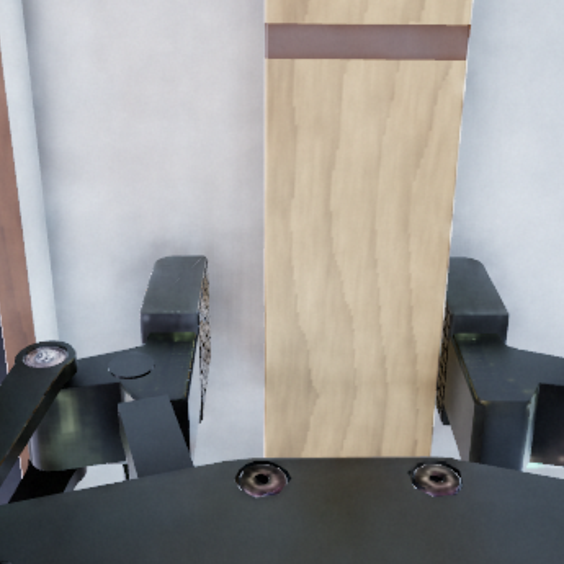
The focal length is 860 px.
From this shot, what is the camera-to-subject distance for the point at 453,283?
12.4 centimetres

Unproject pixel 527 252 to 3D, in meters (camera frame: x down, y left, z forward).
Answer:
(-0.005, -0.039, 0.139)

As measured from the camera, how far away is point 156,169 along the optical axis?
13.2 cm

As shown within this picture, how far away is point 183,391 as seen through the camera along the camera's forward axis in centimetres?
10.5

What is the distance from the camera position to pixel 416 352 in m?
0.113

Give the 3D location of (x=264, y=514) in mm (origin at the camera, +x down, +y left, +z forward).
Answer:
(20, 2, 77)

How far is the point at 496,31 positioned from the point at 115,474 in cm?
9.9

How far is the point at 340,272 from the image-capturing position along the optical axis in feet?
0.353

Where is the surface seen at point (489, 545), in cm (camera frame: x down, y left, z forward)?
(2.2, -1.7, 7.4)

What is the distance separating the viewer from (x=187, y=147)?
0.429 feet

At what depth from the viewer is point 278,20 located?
9.3 centimetres

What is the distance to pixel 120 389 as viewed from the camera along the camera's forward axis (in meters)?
0.107

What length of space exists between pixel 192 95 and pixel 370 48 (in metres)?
0.040

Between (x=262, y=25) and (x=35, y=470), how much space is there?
0.068 meters

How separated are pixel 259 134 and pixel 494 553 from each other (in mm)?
75

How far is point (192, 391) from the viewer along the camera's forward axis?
0.108m

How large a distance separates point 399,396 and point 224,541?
4.7 cm
